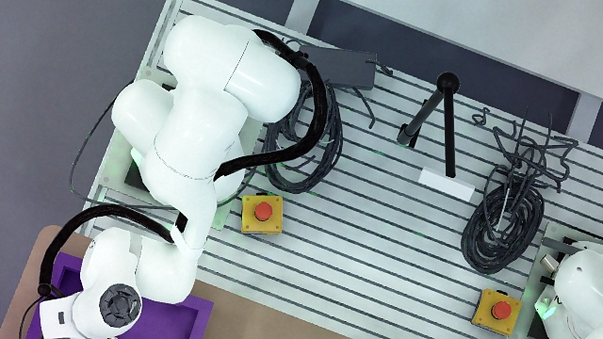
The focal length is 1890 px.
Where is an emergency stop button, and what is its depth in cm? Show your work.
Pixel: (253, 217)
Edges: (241, 213), (282, 213)
Apparent span = 282 - 241 = 41 px
True span ≈ 7.7 cm
Distance from the camera = focal length * true span / apparent span = 1890 * 7.7 / 41 = 355.0 cm
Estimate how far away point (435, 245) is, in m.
3.623
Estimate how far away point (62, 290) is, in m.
3.420
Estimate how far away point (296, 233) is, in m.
3.605
